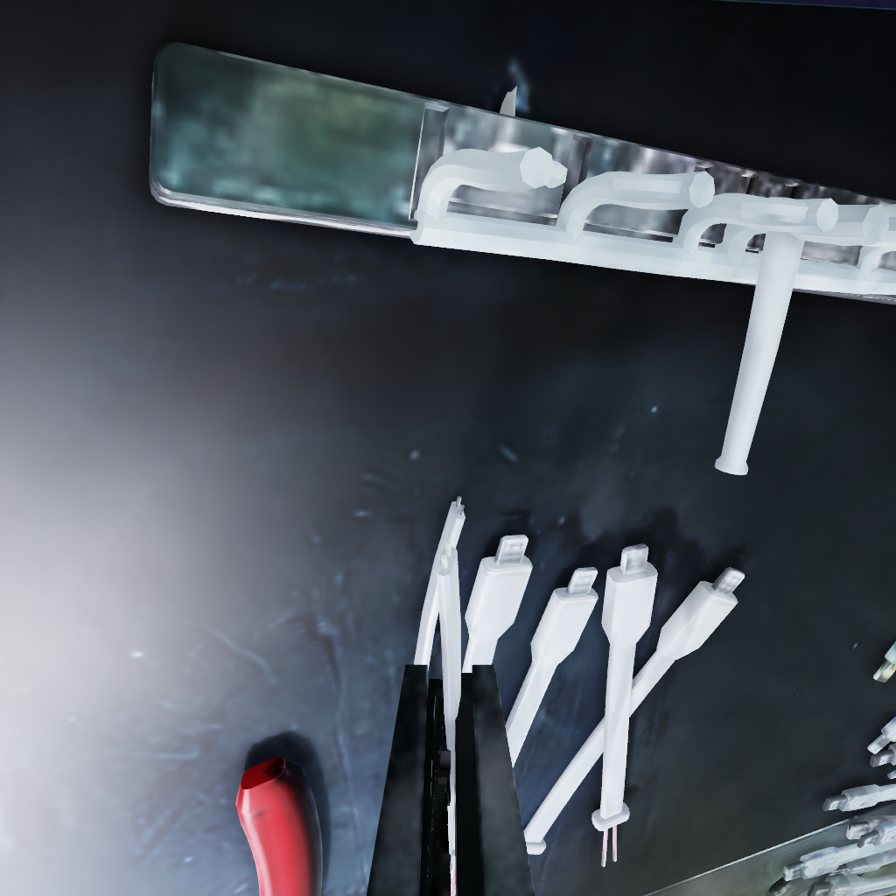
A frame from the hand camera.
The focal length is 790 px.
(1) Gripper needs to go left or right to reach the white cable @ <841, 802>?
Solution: Right, no doubt.
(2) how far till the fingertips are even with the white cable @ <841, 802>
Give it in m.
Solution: The white cable @ <841, 802>: 0.106 metres.
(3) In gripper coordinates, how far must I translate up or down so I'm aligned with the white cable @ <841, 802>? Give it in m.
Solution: Shift 0.128 metres down.
